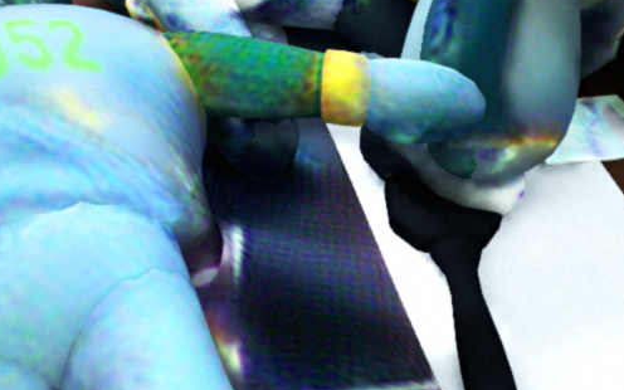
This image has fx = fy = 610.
Between the point at (103, 331) and the black brush at (476, 350), the more distant from the lens is the black brush at (476, 350).
Weighing the point at (442, 44) against the point at (49, 286) for camera distance, the nearer is the point at (49, 286).
The distance between the lens and the point at (474, 373) is 18.3 centimeters.
As the crow flies, the point at (198, 361) to the black brush at (476, 350) is 9.7 centimeters.
Along the camera's viewing axis, the point at (198, 361) is 12.6 centimeters out.
